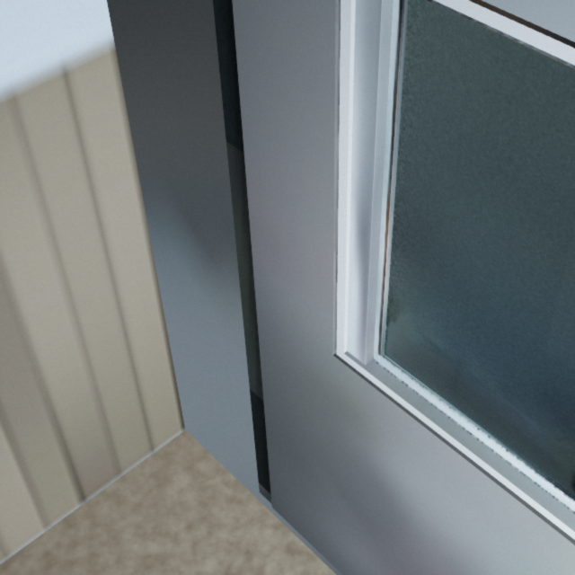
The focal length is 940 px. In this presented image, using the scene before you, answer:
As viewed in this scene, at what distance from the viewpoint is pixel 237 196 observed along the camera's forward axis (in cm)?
219.8

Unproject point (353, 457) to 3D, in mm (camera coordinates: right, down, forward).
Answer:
(168, 432, 2383)

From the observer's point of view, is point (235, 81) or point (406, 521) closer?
point (235, 81)

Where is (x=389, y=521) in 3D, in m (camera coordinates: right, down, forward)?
(0.262, 0.602, 2.417)

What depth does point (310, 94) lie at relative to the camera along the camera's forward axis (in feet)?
5.650

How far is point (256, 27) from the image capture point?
1.741 meters

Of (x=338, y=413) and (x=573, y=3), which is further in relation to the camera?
(x=338, y=413)

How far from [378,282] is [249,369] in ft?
2.708

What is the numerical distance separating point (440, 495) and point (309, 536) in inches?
34.84

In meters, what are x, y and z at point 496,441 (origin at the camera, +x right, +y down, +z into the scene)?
(0.428, 0.315, 1.923)

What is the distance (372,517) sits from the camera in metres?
2.486

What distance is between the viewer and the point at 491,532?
2046 mm

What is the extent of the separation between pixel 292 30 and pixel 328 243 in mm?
467

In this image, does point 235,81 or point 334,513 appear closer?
point 235,81

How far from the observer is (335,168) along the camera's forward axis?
1.788m

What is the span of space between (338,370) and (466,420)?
0.357m

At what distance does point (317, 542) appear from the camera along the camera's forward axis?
289.0 centimetres

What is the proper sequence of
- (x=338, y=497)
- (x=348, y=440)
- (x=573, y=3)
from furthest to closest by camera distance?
(x=338, y=497) > (x=348, y=440) > (x=573, y=3)

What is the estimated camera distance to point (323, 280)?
6.677 feet

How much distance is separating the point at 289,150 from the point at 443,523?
3.138 ft

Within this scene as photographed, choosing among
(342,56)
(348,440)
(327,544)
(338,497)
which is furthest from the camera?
(327,544)

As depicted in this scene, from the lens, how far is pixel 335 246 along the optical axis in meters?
1.937

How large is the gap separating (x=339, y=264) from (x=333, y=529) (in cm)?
108.4
